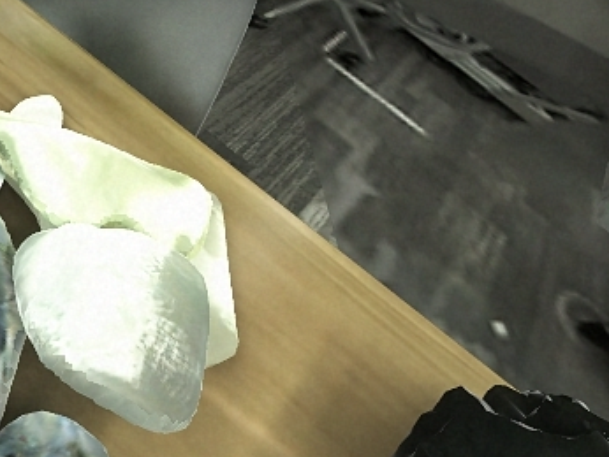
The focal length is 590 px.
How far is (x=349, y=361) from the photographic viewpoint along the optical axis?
0.500 meters

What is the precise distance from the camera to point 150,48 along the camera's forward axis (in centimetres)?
83.6

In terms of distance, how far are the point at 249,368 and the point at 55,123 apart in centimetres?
25.9

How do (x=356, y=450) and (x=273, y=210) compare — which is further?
(x=273, y=210)

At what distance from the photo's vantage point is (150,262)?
1.207 ft

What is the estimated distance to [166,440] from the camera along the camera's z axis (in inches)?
15.41

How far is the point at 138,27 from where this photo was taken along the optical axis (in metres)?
0.856

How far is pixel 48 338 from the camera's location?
0.295m

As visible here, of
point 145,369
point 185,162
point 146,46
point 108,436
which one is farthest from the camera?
point 146,46

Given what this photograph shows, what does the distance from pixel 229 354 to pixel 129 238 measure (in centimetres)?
11.2

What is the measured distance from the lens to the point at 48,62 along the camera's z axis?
21.11 inches

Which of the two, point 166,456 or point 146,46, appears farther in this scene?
point 146,46

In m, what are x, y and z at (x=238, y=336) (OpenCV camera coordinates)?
(-0.053, 0.085, 0.464)

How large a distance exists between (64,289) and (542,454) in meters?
0.264

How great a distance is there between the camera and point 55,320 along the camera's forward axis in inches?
11.82

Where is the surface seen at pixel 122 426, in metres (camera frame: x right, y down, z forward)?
(-0.121, 0.131, 0.383)

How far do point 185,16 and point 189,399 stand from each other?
0.745 meters

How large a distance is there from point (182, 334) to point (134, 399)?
5.7cm

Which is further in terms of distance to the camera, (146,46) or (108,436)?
(146,46)

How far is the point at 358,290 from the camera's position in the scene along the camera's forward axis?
1.808ft

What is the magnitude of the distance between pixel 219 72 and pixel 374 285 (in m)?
0.489

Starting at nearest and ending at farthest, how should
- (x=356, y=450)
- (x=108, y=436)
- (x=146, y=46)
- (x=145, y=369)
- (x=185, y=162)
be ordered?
(x=145, y=369) → (x=108, y=436) → (x=356, y=450) → (x=185, y=162) → (x=146, y=46)

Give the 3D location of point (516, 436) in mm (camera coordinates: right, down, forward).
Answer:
(111, 110, 322)
